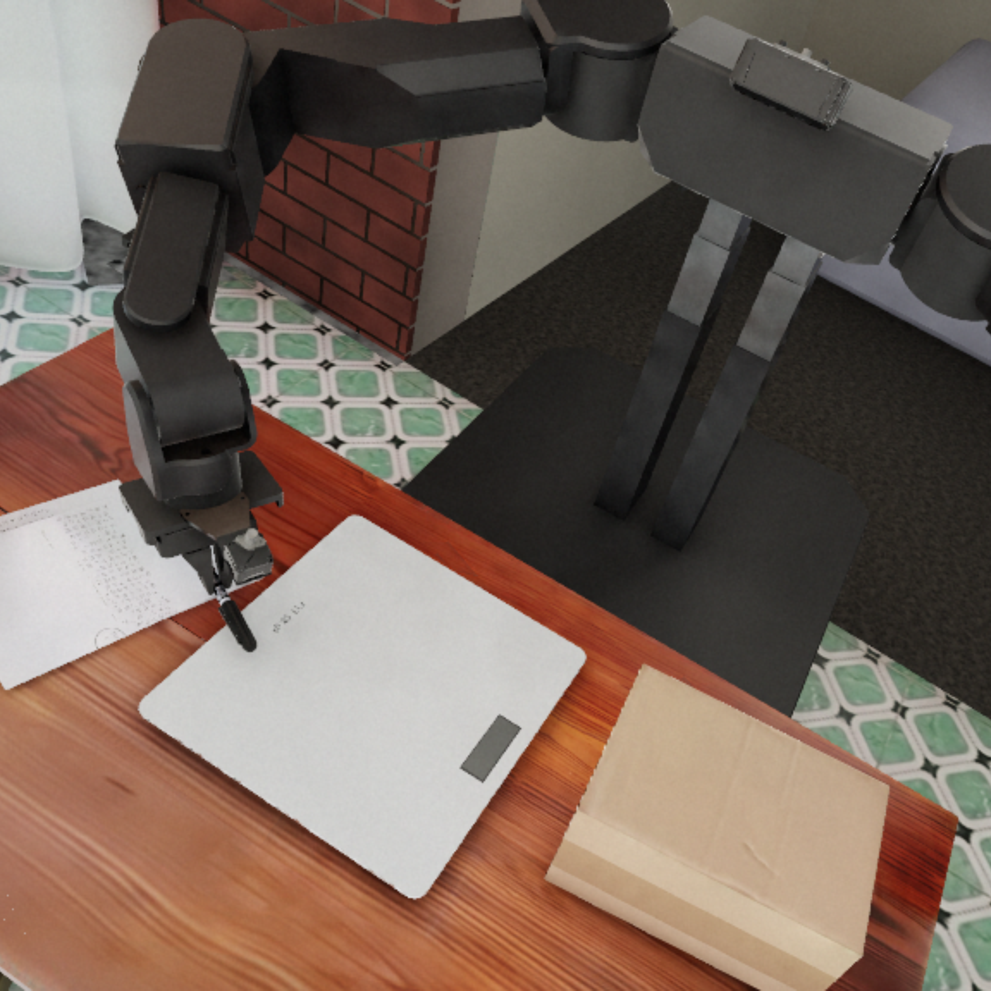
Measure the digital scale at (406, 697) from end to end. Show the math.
Physical span ≈ 26.2 cm
Edge pixels: (247, 605), (504, 779)
Span in the image = √((504 − 247)² + (779 − 605)²) = 310 px
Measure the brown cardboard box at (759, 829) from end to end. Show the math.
Physical span ≈ 21.1 cm
Edge pixels: (603, 750), (873, 887)
Span in the image = √((873 − 603)² + (887 − 750)²) = 303 px
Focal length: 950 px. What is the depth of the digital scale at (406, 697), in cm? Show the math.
Distance from the camera = focal length × physical span / span in the image = 950 × 26.2 / 310 = 80.3 cm
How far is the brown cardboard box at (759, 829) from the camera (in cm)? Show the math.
Distance from the camera = focal length × physical span / span in the image = 950 × 21.1 / 303 = 66.2 cm
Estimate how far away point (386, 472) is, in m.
1.66
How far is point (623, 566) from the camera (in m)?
1.32
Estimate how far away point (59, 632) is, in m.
0.76
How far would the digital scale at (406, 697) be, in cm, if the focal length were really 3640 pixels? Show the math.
Distance from the camera = focal length × physical span / span in the image = 3640 × 26.2 / 310 = 307.6 cm
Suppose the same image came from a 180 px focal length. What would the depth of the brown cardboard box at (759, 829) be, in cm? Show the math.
Distance from the camera = focal length × physical span / span in the image = 180 × 21.1 / 303 = 12.5 cm
